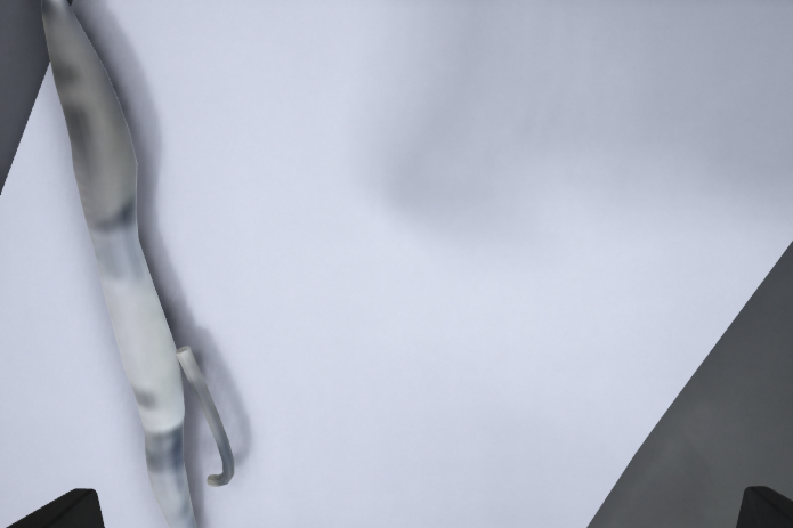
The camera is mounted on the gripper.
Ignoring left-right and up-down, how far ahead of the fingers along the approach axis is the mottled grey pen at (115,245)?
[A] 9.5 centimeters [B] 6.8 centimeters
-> B
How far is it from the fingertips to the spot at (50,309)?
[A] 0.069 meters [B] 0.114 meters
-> B
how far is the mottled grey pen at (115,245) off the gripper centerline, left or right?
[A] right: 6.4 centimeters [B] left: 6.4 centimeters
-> B
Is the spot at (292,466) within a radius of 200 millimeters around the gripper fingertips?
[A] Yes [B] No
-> A
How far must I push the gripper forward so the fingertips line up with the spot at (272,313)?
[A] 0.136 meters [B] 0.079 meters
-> B
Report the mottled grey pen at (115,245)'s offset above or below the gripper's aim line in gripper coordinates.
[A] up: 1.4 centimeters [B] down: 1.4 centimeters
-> A
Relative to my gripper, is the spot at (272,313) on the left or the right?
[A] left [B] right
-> A
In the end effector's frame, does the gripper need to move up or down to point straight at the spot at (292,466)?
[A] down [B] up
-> A
